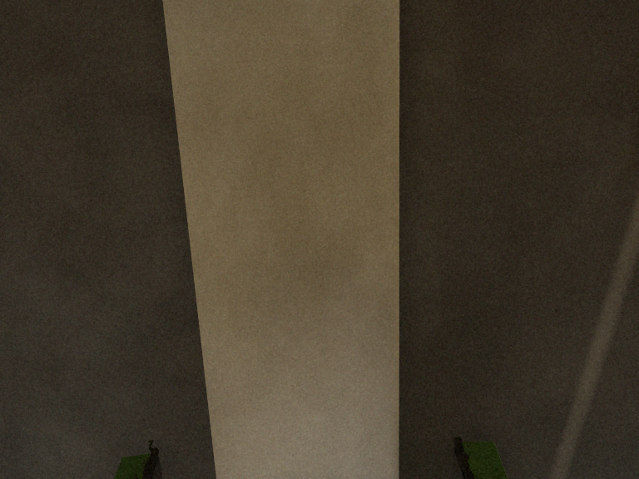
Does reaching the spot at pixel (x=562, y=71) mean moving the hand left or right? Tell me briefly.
Right, no doubt.
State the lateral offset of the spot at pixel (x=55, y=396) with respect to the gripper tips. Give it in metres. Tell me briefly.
From here, 0.072 meters to the left.
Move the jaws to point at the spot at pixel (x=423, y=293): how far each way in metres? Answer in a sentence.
The move is 0.030 meters to the right and 0.030 meters up.
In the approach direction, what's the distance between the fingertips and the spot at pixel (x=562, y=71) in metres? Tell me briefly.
Estimated 0.027 meters.
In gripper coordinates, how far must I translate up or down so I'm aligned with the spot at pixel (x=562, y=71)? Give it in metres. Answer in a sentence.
For the arm to point straight at the spot at pixel (x=562, y=71), its up/down shift in the tool frame is 0.087 meters up.
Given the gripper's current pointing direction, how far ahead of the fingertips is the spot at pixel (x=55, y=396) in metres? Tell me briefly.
The spot at pixel (x=55, y=396): 0.038 meters.
